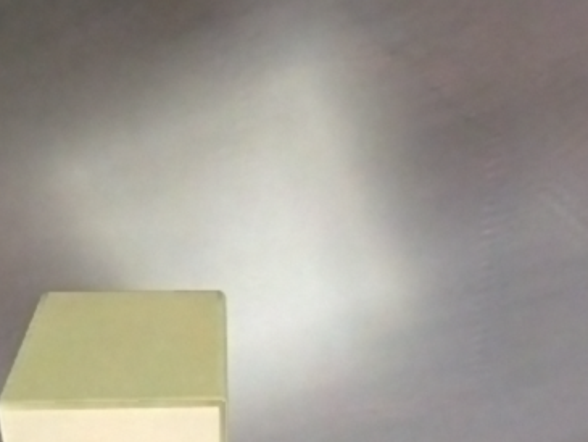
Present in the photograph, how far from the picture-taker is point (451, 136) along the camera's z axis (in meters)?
0.172

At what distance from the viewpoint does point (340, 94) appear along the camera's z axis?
0.166 m

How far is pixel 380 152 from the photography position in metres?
0.172

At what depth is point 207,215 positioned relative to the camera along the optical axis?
174 millimetres

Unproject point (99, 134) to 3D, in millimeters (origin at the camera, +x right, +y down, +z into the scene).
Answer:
(-40, -17, 164)

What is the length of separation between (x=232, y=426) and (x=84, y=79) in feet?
0.306

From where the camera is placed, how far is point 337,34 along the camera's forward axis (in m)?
0.160

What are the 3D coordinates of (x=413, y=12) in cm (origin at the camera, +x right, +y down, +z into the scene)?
(2.2, -3.9, 16.0)

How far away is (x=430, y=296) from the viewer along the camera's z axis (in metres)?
0.188

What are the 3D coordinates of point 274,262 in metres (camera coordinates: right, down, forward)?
(-0.005, 0.009, 0.180)

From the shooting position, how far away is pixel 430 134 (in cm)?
17.1

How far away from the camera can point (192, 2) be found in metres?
0.155

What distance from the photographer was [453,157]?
174 millimetres
